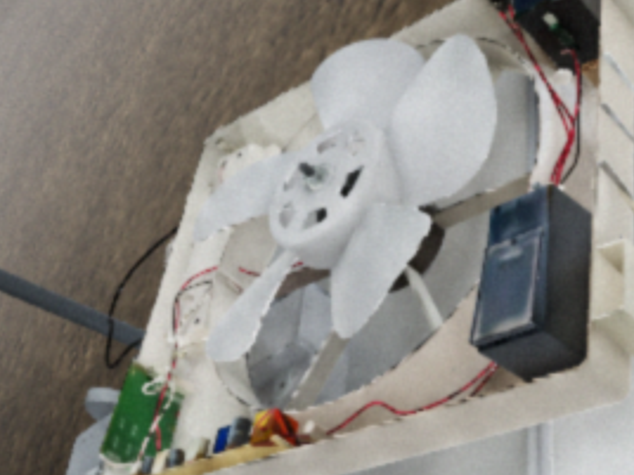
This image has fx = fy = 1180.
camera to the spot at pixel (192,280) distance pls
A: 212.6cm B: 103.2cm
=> B
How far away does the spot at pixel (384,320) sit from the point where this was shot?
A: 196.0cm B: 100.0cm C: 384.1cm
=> B
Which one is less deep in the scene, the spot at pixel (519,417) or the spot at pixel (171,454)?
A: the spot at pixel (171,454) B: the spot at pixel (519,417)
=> B
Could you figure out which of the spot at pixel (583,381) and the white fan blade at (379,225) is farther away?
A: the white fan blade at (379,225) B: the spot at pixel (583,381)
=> A
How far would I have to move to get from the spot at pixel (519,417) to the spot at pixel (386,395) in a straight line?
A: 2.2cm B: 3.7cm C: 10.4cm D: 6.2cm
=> C
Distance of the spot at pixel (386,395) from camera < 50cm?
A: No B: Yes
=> A
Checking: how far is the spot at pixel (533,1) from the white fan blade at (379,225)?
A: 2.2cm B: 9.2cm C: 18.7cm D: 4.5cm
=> C
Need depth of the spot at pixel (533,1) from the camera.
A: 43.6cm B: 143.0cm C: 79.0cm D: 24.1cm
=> C
